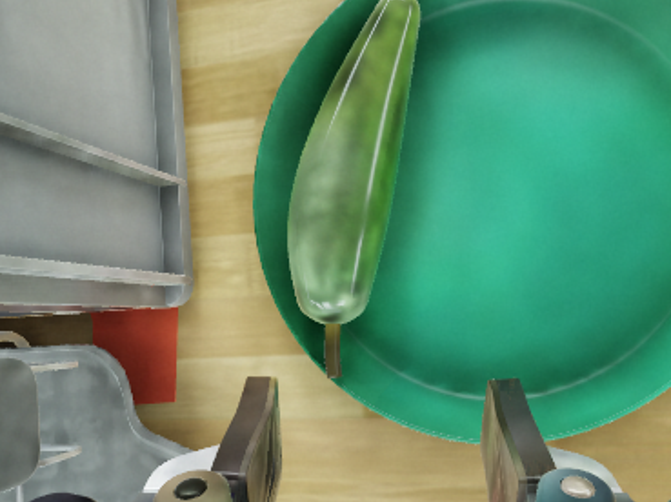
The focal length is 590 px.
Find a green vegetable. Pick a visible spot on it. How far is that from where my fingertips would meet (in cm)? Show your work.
Where the fingertips would meet: at (380, 409), depth ~ 14.4 cm
Green vegetable: at (326, 259), depth ~ 21.1 cm
Forward = object depth - fingertip depth = 21.1 - 14.4 = 6.7 cm
Right of the fingertips ~ -1.8 cm
Down from the fingertips ~ -4.3 cm
Total distance = sqrt(forward**2 + right**2 + down**2) = sqrt(6.7**2 + (-1.8)**2 + (-4.3)**2) = 8.2 cm
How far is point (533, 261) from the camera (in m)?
0.23
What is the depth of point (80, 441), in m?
0.26
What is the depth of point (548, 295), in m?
0.23
